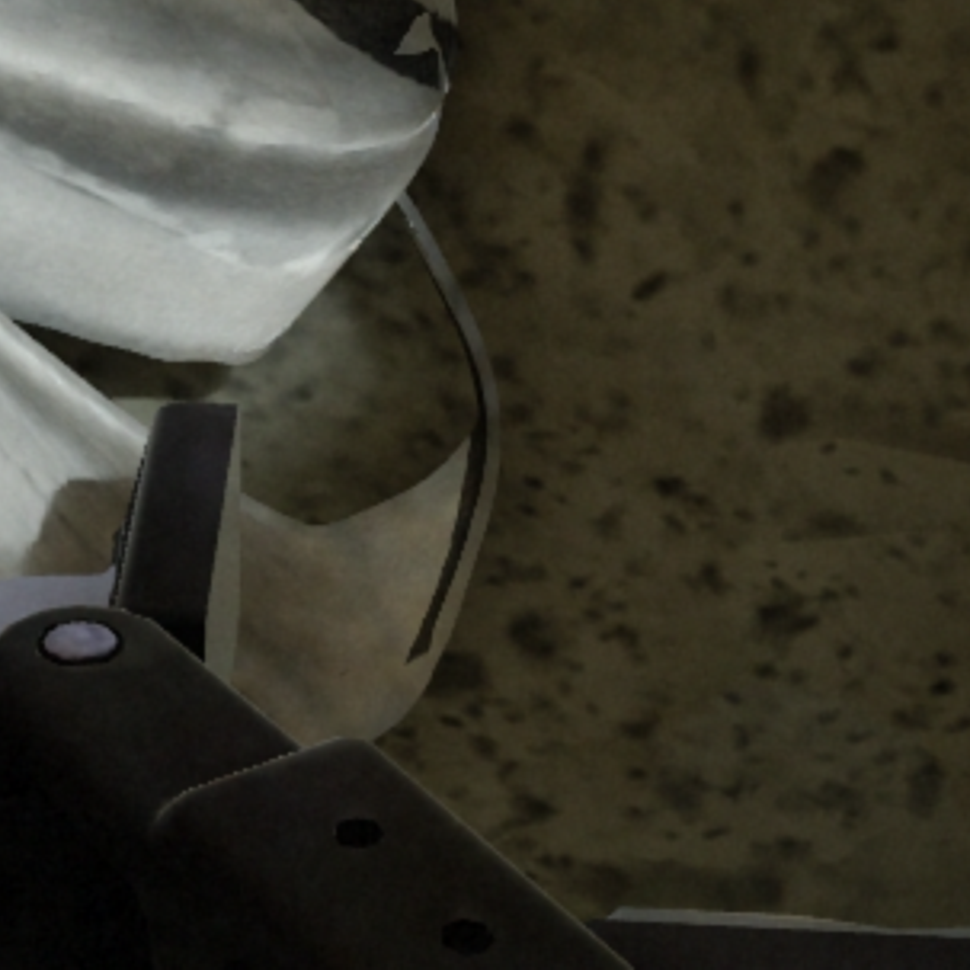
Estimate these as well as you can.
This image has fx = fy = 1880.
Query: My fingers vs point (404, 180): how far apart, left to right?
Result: 0.9in left
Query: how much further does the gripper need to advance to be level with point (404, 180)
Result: 1.7in
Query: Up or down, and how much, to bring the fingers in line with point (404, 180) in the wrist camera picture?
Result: 0.6in up
